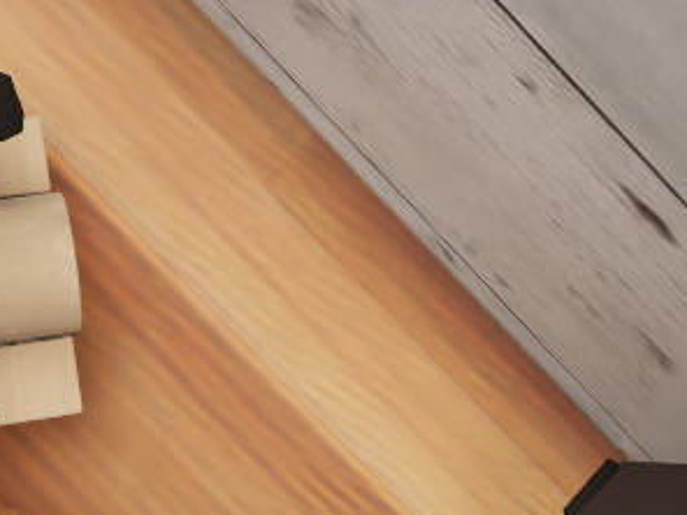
* **the wooden cylinder near (22, 272) observed depth:** 301mm
* **depth to the spot at pixel (312, 328):** 359mm
* **sensor-to-spot at pixel (156, 242) distance:** 352mm
* **depth at the spot at pixel (163, 418):** 349mm
* **the spot at pixel (451, 309) distance from lens:** 367mm
